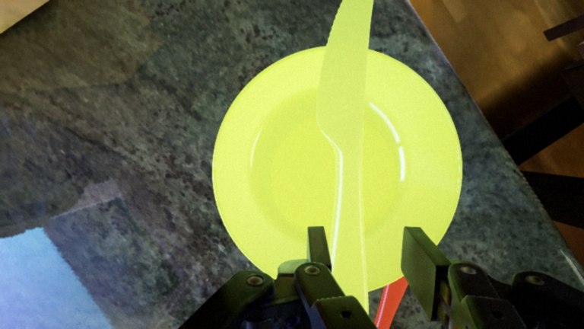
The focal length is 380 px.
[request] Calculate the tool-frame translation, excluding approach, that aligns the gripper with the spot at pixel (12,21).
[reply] The sideways and vertical offset from the gripper's axis to the spot at pixel (12,21) is 24.9 centimeters left and 11.4 centimeters up.
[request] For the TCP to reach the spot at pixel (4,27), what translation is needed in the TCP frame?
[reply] Roughly 25.6 centimeters left, 11.0 centimeters up and 15.9 centimeters forward.
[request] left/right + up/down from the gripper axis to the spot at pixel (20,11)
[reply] 24.0 centimeters left and 12.2 centimeters up in the gripper frame.
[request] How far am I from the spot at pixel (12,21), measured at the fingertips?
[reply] Around 31.8 centimeters to the spot at pixel (12,21).
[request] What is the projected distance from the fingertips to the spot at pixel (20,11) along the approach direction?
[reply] Still 15.7 centimeters.
